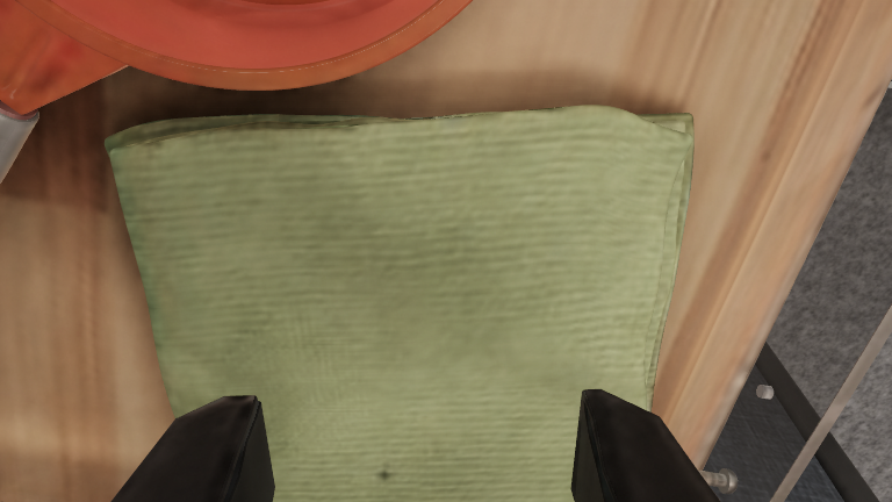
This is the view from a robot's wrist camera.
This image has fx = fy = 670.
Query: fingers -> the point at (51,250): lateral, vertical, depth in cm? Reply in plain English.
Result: To get to the point at (51,250): 7.6 centimetres to the left, 1.8 centimetres up and 3.3 centimetres forward.
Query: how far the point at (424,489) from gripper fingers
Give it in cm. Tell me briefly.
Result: approx 3.7 centimetres
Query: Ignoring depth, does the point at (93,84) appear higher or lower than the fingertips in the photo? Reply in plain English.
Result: In the photo, the point at (93,84) appears higher than the fingertips.
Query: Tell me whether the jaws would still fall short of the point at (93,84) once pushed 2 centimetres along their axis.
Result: yes
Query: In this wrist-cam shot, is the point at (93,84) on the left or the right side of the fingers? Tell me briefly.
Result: Easy: left.
